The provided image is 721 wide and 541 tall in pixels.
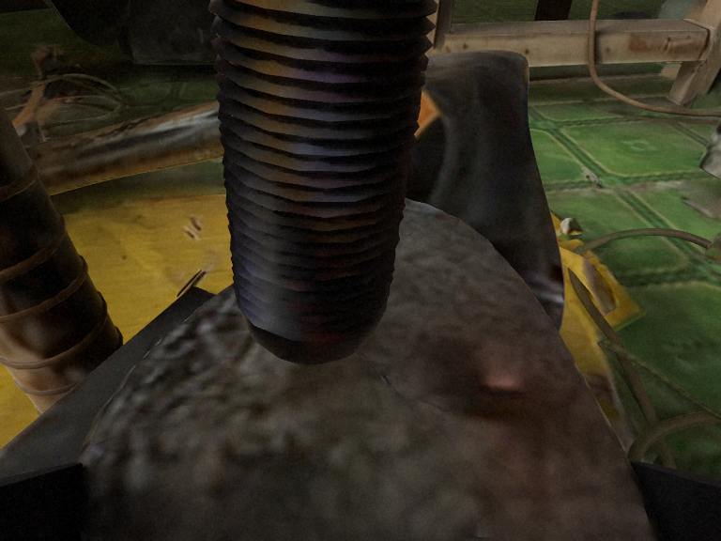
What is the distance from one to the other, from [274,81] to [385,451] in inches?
2.44

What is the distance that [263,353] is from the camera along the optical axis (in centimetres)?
9.5

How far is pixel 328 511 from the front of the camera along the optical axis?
7.1cm

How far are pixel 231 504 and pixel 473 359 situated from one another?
0.164 feet

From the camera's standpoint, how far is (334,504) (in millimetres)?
72

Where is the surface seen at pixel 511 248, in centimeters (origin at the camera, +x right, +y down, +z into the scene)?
(4.3, -0.6, 13.8)

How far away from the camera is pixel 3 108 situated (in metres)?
0.097

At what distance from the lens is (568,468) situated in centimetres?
7.7

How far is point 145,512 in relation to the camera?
7.1 cm

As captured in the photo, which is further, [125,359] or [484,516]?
[125,359]

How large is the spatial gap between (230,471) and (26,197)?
2.90 inches

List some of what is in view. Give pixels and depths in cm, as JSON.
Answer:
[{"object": "rusty metal contraption", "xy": [301, 189], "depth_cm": 4.3}, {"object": "tan hanging cable", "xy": [627, 100], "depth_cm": 55.7}, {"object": "brown power cord", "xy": [675, 424], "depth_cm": 24.9}]

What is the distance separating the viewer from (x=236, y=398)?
0.086 meters

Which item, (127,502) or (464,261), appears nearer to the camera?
(127,502)

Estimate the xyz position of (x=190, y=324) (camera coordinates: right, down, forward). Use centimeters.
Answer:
(-3.6, 1.1, 10.1)

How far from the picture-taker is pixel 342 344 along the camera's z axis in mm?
56

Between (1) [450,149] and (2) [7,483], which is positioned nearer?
(2) [7,483]
